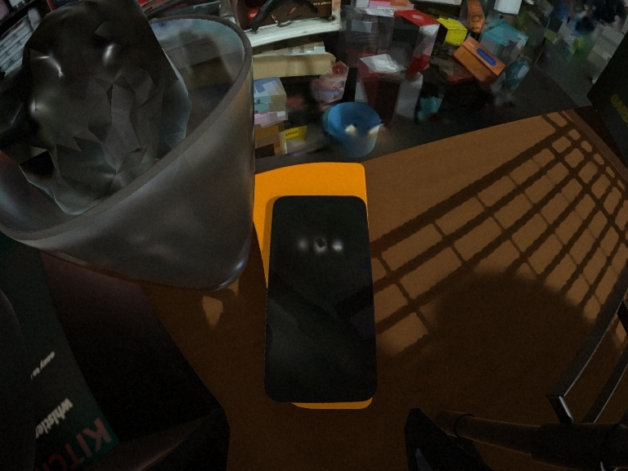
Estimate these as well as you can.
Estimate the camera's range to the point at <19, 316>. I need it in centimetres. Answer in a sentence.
The camera sees the point at <19, 316> at a depth of 9 centimetres.

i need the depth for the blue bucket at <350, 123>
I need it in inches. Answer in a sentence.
Looking through the camera, the blue bucket at <350, 123> is about 43 inches away.

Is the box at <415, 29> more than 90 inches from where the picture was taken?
no

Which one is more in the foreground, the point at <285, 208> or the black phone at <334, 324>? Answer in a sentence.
Of the point at <285, 208> and the black phone at <334, 324>, the one in front from the camera's view is the black phone at <334, 324>.

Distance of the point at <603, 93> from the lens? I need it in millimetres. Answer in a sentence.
From where the picture was taken, the point at <603, 93> is about 340 millimetres away.

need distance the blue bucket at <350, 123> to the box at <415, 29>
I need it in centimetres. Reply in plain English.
Straight-line distance, the blue bucket at <350, 123> to the box at <415, 29>: 47 centimetres.

